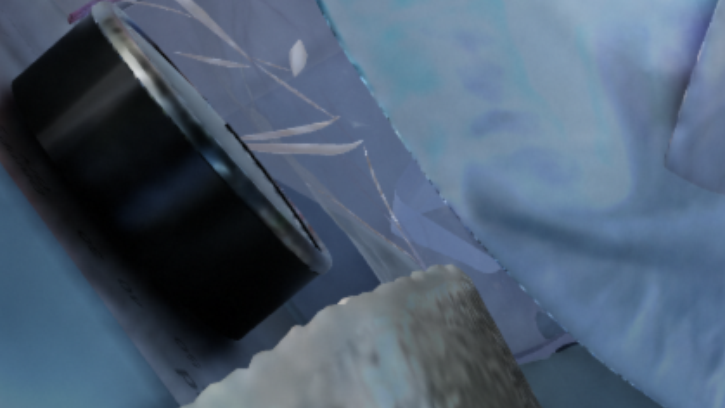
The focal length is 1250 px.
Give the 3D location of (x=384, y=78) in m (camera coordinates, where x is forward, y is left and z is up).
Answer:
(0.311, -0.005, 0.031)

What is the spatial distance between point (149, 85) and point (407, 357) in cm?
6.4

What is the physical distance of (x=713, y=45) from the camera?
0.332 m

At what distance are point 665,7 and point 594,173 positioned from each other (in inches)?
1.92

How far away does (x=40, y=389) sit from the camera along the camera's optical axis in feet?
0.522

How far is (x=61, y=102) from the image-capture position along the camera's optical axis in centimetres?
20.6

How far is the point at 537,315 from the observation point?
0.361 m

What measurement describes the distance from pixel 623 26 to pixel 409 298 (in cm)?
17.8

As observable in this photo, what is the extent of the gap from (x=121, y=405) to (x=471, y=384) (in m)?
0.053

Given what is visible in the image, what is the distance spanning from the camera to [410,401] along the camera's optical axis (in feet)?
0.553

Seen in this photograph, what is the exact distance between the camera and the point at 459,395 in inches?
7.04

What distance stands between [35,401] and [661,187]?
0.223m

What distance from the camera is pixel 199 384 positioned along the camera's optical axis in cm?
18.3

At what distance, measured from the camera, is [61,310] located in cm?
16.4

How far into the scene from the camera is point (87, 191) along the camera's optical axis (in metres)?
0.201

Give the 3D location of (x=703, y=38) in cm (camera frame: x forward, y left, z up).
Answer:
(34.1, -9.1, 4.4)

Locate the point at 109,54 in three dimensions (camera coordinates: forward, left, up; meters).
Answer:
(0.207, 0.042, 0.025)
